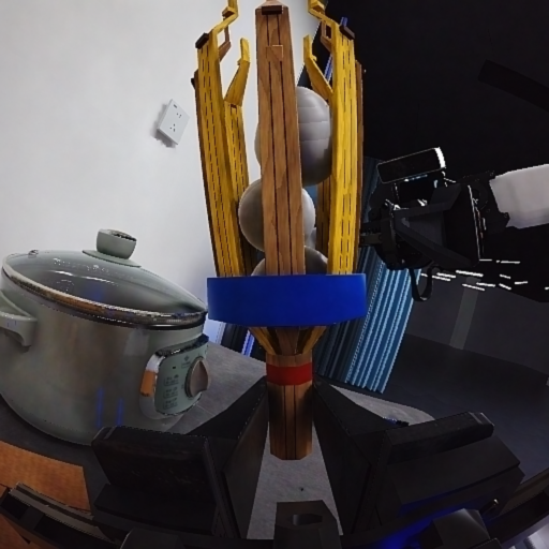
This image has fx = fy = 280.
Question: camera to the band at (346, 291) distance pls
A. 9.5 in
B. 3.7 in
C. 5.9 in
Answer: B

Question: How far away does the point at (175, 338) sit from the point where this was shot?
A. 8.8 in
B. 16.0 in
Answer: A

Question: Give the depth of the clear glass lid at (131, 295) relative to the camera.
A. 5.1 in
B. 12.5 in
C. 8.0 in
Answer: C

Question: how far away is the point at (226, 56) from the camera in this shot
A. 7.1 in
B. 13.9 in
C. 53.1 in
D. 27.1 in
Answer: D

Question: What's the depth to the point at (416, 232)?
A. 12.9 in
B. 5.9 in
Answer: B

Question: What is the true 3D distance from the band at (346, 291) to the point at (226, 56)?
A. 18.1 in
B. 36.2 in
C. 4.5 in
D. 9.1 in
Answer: B

